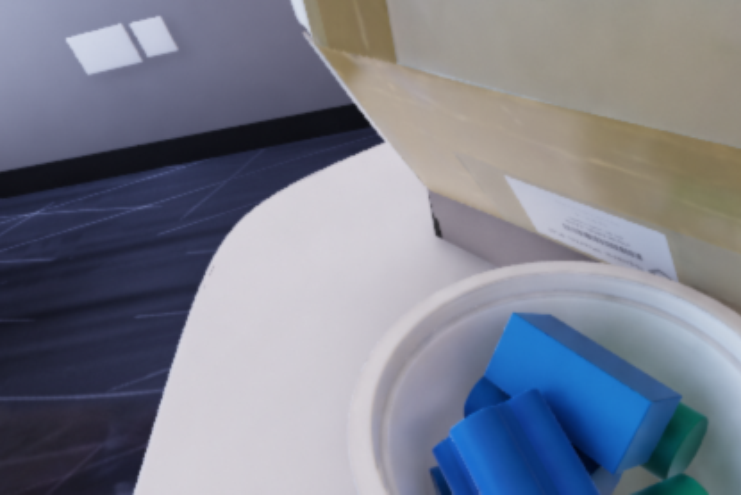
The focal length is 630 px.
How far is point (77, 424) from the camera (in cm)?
132.7
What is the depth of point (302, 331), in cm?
35.4
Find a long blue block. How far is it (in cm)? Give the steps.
Pixel: (609, 431)
Edges: (498, 342), (658, 441)
Size in the image = √((658 − 498)² + (441 − 342)²) = 188 px
True size ≈ 6.6 cm
Depth = focal length × true size / size in the image = 630 × 6.6 / 188 = 22.1 cm
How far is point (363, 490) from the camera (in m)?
0.201
